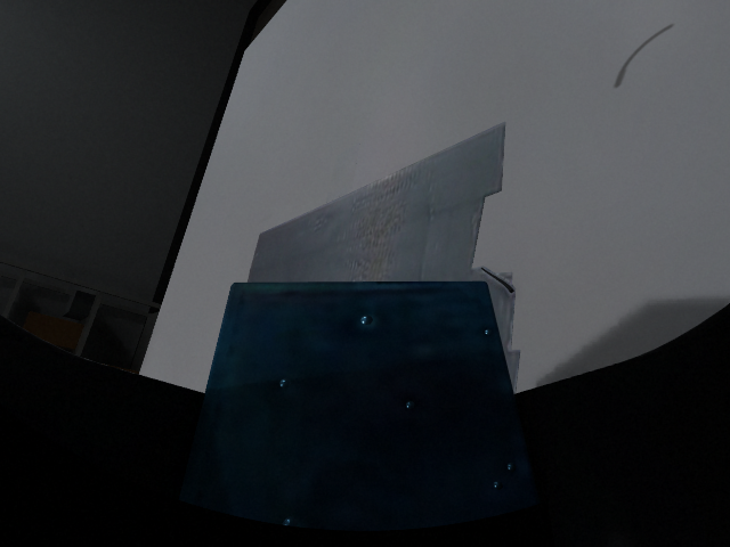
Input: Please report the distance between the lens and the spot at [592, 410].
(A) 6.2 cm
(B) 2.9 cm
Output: (A) 6.2 cm
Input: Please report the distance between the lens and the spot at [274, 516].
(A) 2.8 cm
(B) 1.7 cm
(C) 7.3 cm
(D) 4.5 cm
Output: (C) 7.3 cm
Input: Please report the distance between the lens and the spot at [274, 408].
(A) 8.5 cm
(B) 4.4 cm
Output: (A) 8.5 cm
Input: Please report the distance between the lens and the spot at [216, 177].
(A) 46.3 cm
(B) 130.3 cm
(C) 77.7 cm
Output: (C) 77.7 cm
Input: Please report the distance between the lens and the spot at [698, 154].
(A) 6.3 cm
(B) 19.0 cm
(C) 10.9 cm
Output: (B) 19.0 cm
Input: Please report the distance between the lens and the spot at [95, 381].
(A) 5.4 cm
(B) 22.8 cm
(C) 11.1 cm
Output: (A) 5.4 cm
